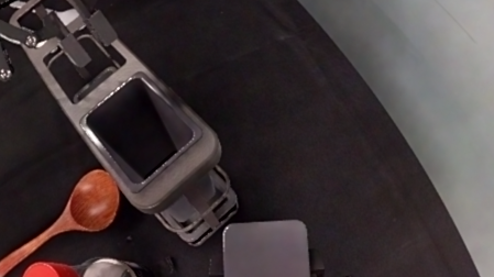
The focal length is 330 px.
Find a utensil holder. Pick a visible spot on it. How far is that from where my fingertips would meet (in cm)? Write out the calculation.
Where the fingertips would meet: at (265, 268), depth ≈ 17.6 cm
Utensil holder: at (168, 179), depth ≈ 17.0 cm
Ahead = object depth − fingertip depth = 17.0 − 17.6 = -0.6 cm
Right of the fingertips ≈ -5.2 cm
Down from the fingertips ≈ -5.0 cm
Distance = √(ahead² + right² + down²) = √((-0.6)² + (-5.2)² + (-5.0)²) = 7.2 cm
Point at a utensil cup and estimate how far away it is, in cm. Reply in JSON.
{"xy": [140, 119], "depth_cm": 22.6}
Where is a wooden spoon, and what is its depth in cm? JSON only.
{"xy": [100, 208], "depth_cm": 33.1}
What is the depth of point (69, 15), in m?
0.429
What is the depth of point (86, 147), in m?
0.358
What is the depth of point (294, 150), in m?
0.341
